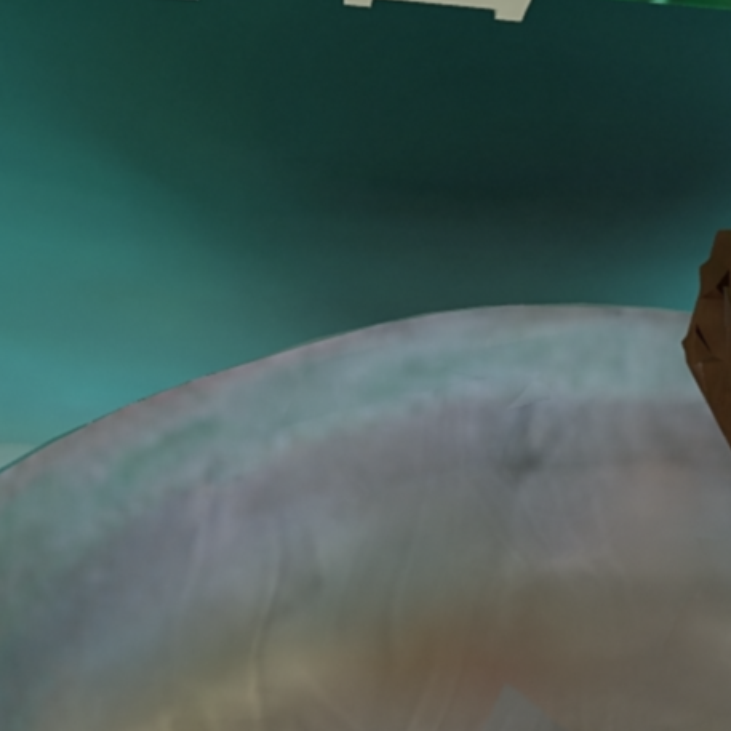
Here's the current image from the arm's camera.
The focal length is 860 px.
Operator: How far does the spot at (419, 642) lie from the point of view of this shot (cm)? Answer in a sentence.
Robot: In this image, the depth of the spot at (419, 642) is roughly 13.3 cm.
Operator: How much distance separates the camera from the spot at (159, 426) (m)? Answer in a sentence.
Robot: The depth of the spot at (159, 426) is 0.119 m.
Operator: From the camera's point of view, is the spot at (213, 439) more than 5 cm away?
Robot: Yep
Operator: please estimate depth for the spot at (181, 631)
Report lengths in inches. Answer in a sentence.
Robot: Looking through the camera, the spot at (181, 631) is about 4.5 in away.
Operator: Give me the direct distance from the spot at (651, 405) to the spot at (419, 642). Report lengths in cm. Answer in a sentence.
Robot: The estimated distance from the spot at (419, 642) to the spot at (651, 405) is 5.0 cm.
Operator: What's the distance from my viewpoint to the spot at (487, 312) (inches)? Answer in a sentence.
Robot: The spot at (487, 312) has a depth from the camera of 5.2 in.
